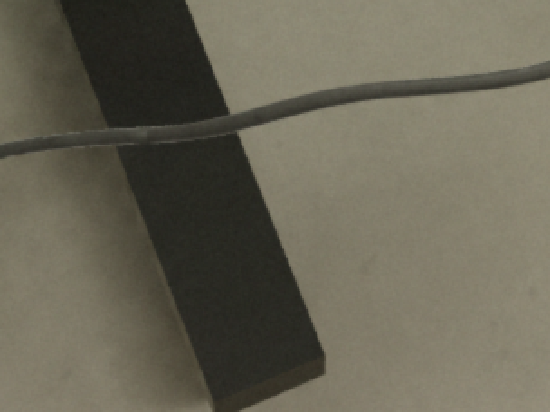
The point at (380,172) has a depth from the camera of 2.09 meters.
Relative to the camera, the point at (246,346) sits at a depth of 1.95 meters.
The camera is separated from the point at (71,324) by 2.07 meters.
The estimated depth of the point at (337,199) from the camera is 2.08 meters.
